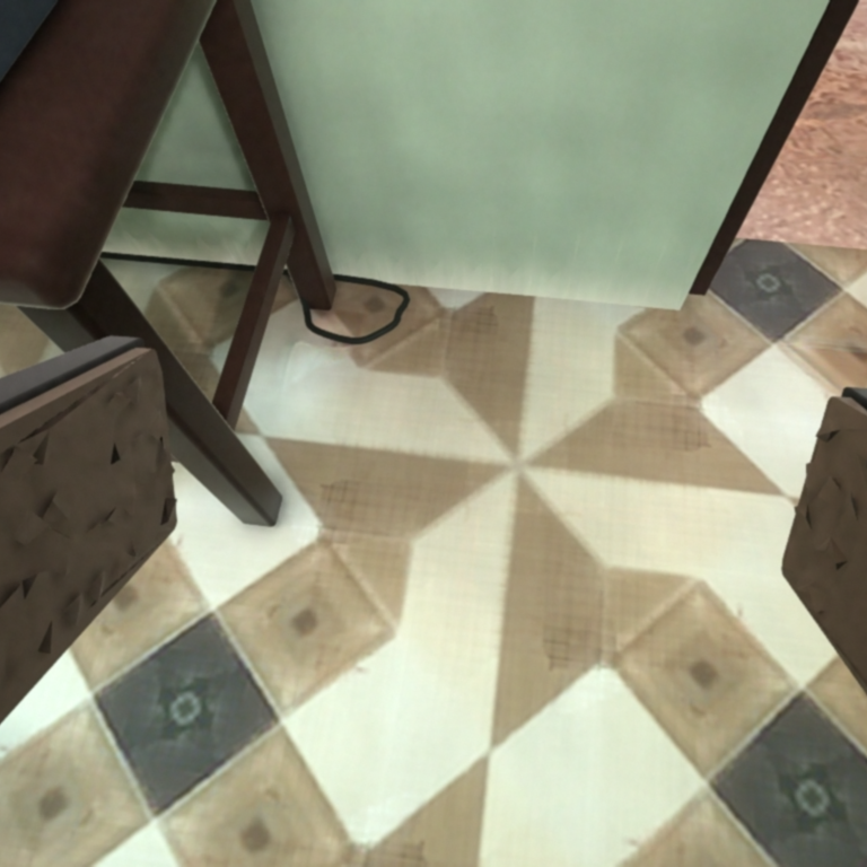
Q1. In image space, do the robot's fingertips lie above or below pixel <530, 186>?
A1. Below.

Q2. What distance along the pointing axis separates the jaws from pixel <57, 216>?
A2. 26.2 cm.

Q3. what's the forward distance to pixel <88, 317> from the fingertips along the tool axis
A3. 28.0 cm.

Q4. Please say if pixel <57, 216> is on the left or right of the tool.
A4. Left.

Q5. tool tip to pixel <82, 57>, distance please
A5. 42.7 cm.

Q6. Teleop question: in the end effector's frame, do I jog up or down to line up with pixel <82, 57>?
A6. Up.

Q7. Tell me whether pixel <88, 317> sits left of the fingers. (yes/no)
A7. Yes.

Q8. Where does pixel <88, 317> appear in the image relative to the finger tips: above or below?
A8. Above.

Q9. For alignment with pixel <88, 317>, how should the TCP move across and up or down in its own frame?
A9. 22.6 cm to the left and 4.3 cm down.

